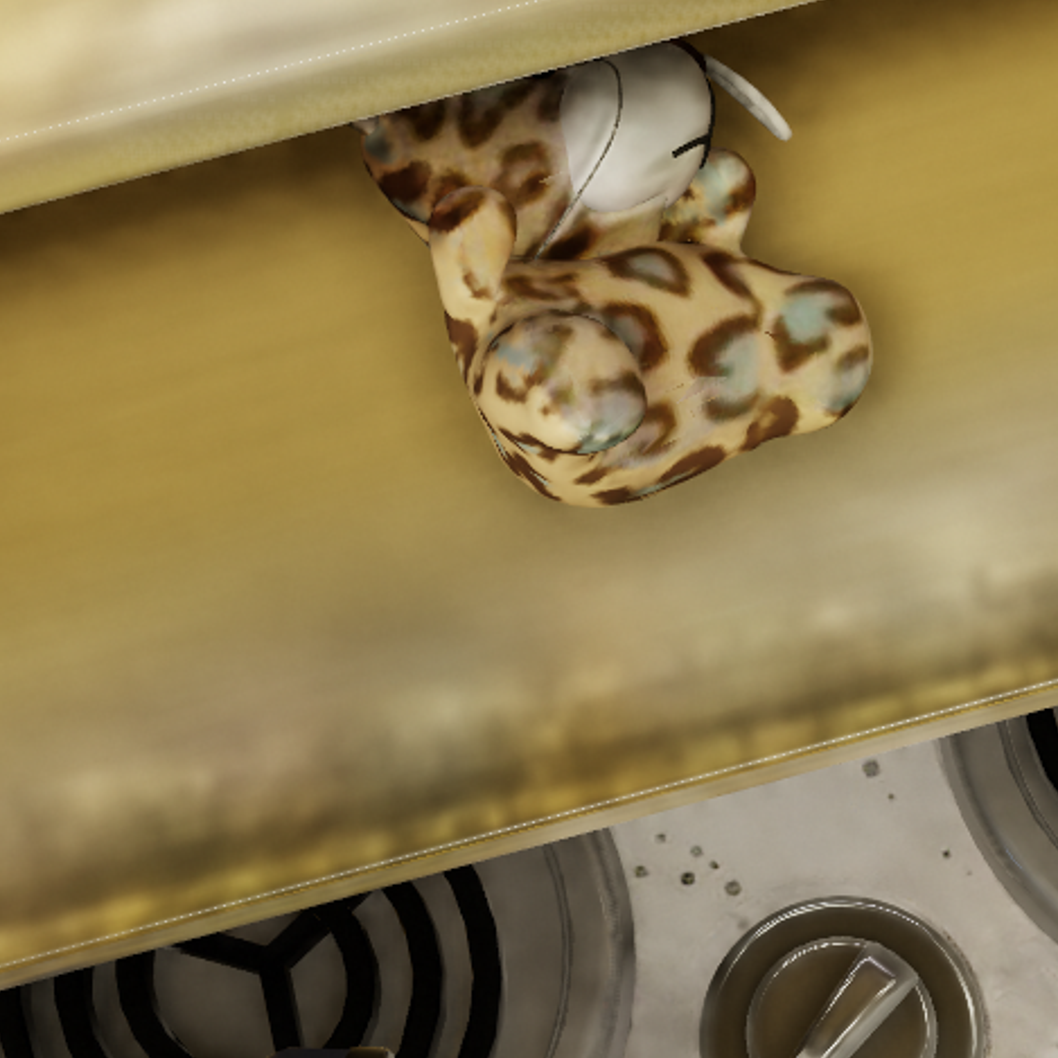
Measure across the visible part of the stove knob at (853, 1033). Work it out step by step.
Actual size ≈ 3.5 cm
Opposite edges: (746, 1033), (935, 1033)
Size in the image = 935 − 746 = 189 px
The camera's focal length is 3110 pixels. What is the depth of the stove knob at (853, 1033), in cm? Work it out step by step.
Distance = focal length × actual size / size in the image = 3110 × 3.5 / 189 = 57.6 cm
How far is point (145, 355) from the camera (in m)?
0.379
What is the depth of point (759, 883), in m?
0.599
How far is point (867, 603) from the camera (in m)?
0.361
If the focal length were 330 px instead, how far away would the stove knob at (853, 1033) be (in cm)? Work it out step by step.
Distance = focal length × actual size / size in the image = 330 × 3.5 / 189 = 6.1 cm
